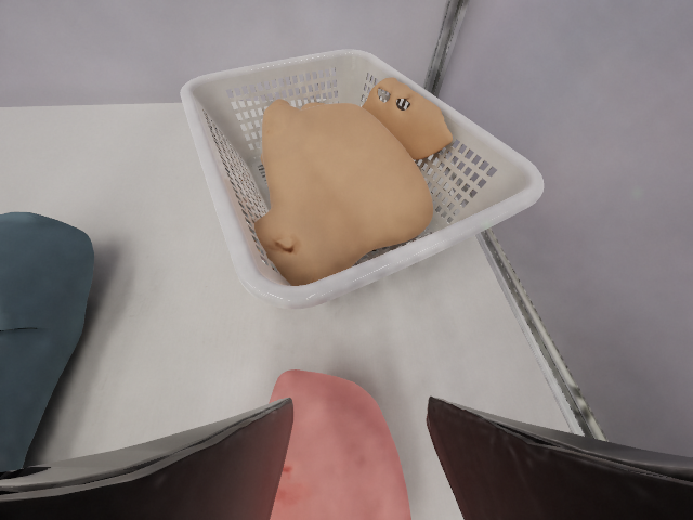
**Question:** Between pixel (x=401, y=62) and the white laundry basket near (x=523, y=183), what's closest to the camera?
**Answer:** The white laundry basket near (x=523, y=183).

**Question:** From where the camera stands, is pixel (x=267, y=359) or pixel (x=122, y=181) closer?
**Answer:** Pixel (x=267, y=359).

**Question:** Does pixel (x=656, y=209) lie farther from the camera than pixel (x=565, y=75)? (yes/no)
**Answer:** No.

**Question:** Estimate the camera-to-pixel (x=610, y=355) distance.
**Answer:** 21.7 cm.

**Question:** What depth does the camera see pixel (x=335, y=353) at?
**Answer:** 21.1 cm.

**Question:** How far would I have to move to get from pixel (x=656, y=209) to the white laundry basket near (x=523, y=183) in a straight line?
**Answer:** 10.4 cm.

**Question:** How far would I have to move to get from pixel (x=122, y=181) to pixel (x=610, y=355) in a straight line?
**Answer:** 65.2 cm.

